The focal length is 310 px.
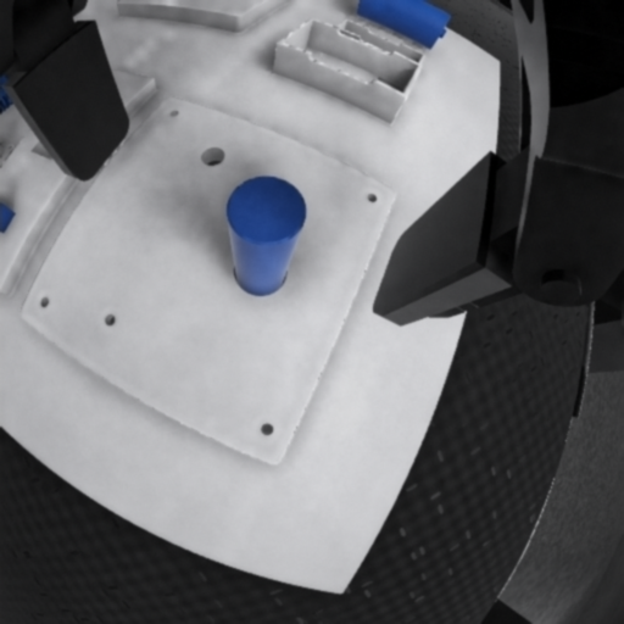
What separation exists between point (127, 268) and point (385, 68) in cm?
16.1

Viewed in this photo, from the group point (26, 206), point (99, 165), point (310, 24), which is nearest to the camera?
point (99, 165)

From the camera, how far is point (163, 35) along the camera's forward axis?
0.122 meters

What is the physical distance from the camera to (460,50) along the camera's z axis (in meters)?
0.169

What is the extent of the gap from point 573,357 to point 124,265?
0.228 metres

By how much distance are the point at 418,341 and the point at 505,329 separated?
0.056 meters

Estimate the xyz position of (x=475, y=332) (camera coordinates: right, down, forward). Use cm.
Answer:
(7.4, 0.9, 12.8)

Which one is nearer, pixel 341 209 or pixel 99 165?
pixel 99 165

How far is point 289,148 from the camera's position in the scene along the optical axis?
110 millimetres

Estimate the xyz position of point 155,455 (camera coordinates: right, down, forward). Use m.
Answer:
(-0.053, 0.049, 0.090)

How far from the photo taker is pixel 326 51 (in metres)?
0.135

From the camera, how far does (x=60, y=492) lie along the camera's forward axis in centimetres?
8.3

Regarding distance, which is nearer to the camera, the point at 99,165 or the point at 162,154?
the point at 99,165

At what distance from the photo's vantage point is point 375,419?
10.6 centimetres

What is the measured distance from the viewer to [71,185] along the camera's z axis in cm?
9.7

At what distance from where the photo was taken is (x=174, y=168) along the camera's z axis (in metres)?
0.100

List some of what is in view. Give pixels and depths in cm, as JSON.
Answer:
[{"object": "thick blue cylinder", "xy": [416, 12], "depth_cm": 12.9}]

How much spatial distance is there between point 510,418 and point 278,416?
0.112 m
